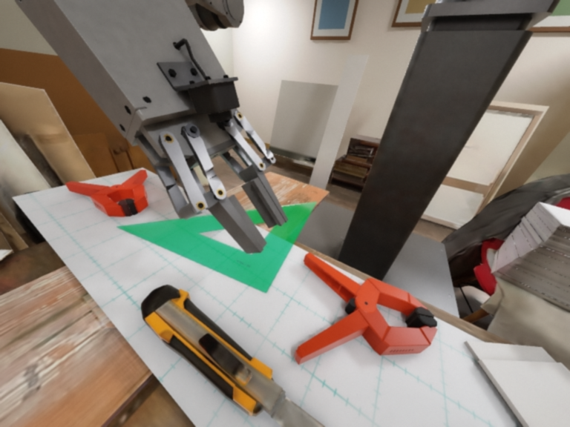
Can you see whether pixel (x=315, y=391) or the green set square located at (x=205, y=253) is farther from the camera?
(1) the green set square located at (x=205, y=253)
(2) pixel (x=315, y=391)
(1)
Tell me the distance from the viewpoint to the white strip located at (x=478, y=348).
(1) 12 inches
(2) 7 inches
(2)
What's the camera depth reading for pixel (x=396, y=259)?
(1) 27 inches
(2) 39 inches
(1)
